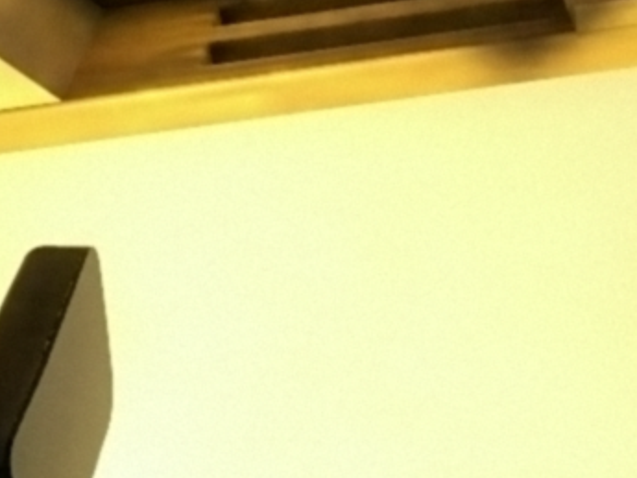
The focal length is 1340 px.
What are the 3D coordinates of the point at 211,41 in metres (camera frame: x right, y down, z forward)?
(-0.021, -0.038, 0.260)

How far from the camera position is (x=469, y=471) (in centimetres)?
35.2

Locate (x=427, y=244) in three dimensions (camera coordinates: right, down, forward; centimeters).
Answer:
(2.6, 0.1, 31.9)

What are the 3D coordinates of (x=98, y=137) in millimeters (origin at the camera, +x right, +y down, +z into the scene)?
(-40, -19, 248)

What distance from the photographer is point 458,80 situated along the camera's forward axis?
9.46 inches

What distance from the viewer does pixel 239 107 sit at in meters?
0.244

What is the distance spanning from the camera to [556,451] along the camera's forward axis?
34.8 cm

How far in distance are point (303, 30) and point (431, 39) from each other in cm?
2.8

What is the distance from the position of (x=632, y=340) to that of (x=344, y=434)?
7.7 cm

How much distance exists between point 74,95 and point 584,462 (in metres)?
0.175

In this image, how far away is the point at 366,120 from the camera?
0.304 meters

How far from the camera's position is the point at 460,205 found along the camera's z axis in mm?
314

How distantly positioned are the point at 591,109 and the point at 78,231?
0.404 feet

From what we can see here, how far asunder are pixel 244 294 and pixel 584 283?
0.082 metres

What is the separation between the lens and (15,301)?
0.132 metres

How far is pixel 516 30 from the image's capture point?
0.786ft

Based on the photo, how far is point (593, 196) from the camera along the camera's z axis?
312mm
